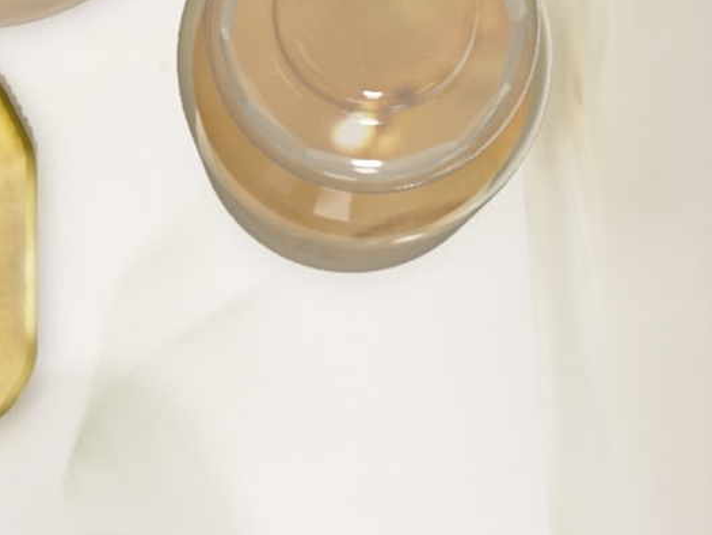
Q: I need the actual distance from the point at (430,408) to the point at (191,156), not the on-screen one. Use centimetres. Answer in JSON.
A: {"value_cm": 9.0}
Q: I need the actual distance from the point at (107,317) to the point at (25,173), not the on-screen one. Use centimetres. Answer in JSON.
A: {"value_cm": 4.2}
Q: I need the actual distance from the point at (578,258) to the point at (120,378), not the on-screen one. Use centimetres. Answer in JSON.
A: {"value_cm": 13.3}
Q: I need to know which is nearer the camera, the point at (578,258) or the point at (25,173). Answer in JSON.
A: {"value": "point at (578,258)"}
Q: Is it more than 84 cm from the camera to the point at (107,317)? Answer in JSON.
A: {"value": false}
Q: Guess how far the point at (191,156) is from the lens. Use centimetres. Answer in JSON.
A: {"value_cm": 42.2}
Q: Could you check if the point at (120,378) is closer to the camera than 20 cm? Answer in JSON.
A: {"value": false}
